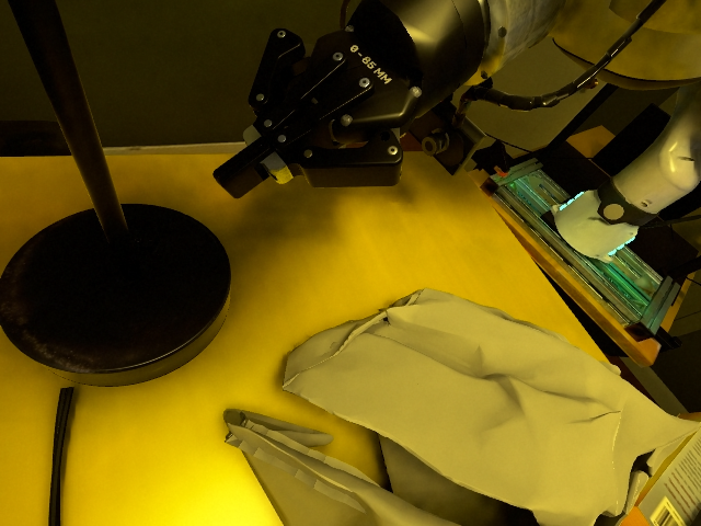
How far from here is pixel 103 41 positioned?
1146 millimetres

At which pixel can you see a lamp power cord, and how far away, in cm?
[64, 402], 16.7 cm

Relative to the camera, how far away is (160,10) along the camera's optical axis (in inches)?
45.23

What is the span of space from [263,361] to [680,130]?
818 millimetres

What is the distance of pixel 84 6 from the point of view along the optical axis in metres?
1.05

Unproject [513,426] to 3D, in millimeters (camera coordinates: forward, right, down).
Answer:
(155, 80, 81)

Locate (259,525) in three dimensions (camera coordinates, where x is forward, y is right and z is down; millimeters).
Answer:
(175, -51, 145)

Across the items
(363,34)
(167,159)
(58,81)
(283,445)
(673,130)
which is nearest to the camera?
(58,81)

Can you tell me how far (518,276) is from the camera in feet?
1.19

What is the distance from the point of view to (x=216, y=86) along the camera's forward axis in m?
1.46

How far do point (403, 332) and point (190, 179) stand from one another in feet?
0.76

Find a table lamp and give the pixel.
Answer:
(95, 315)

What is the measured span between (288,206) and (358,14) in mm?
164

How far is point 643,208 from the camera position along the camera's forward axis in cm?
64.4

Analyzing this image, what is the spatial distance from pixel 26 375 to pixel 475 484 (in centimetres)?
24.0

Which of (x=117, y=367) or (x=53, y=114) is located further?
(x=53, y=114)

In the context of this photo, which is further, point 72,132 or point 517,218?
point 517,218

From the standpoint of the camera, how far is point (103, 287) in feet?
0.61

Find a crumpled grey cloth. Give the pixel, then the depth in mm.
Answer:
[550, 412], 161 mm

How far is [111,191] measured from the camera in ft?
0.45
